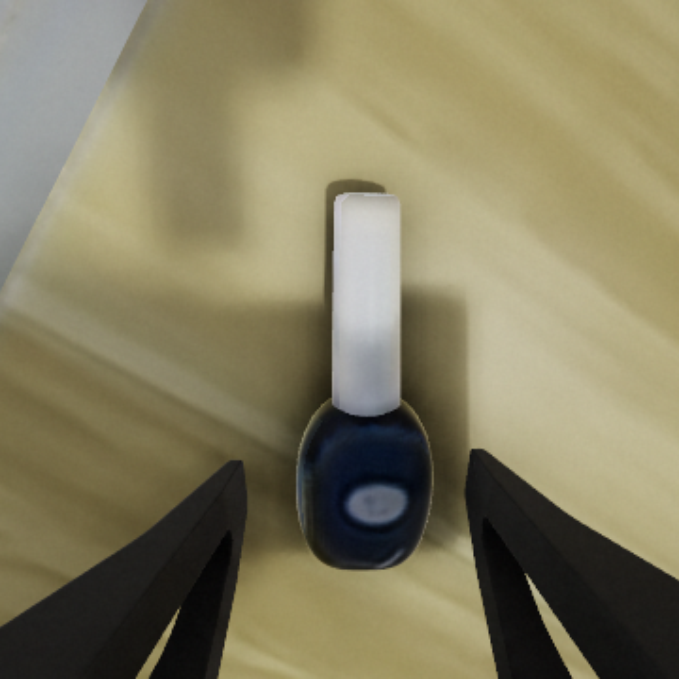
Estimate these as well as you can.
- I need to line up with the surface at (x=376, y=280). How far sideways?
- 0.5 centimetres right
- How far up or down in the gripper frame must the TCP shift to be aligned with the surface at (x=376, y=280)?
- 4.3 centimetres up
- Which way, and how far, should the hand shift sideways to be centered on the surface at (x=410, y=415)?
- 1.3 centimetres right
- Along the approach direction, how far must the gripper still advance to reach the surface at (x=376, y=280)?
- Approximately 1.2 centimetres
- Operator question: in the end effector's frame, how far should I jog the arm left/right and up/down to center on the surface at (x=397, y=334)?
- 0.9 centimetres right and 3.0 centimetres up
